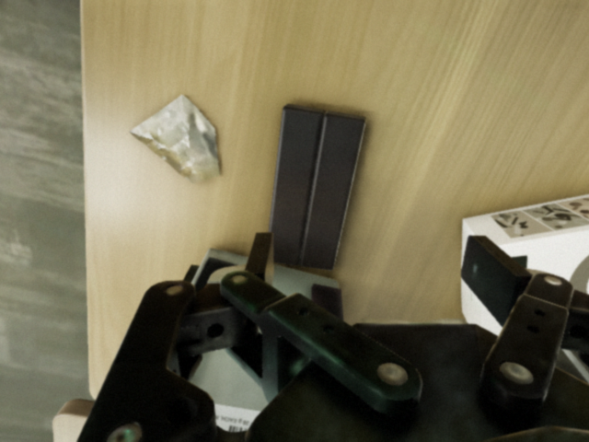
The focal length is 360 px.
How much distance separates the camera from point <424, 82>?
28.4 centimetres
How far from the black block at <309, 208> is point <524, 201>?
19.6 centimetres
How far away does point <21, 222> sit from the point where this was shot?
109.3 centimetres
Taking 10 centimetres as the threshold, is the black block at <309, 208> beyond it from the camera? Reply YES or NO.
YES
